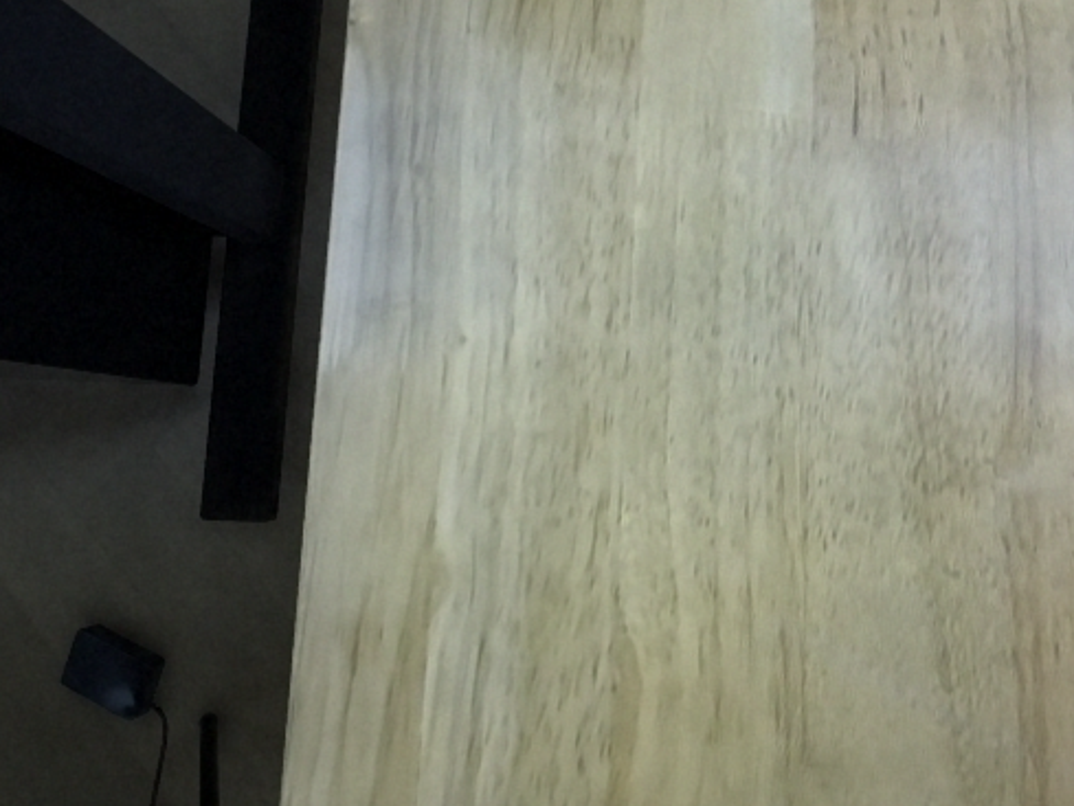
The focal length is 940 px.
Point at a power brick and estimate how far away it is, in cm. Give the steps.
Position in the image: (126, 692)
Endpoints: (70, 650), (155, 693)
Span in the image = √((155 - 70)² + (693 - 650)²) = 95 px
True span ≈ 8.6 cm
Depth = focal length × true span / span in the image = 940 × 8.6 / 95 = 85.1 cm
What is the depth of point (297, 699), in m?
0.25
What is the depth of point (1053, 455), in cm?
25.9
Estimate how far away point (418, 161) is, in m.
0.27
